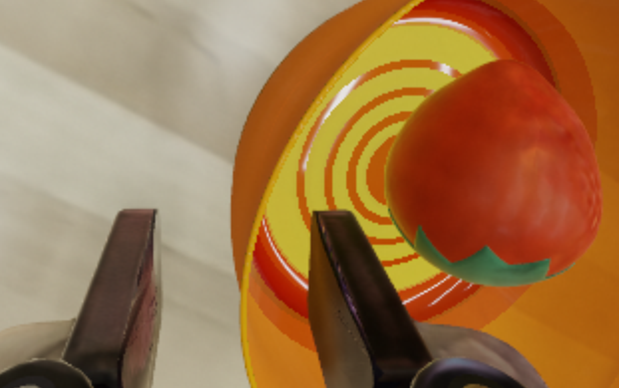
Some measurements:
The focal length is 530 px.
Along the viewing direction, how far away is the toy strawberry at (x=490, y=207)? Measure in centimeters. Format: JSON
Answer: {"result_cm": 11.2}
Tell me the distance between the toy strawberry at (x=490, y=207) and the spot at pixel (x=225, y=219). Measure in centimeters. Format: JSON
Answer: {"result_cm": 6.2}
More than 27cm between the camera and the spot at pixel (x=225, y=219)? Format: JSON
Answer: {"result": false}
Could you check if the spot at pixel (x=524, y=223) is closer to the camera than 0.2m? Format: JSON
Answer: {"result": true}
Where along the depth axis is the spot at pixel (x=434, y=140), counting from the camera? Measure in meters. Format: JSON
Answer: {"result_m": 0.119}
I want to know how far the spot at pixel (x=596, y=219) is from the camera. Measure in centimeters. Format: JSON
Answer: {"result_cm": 12.0}
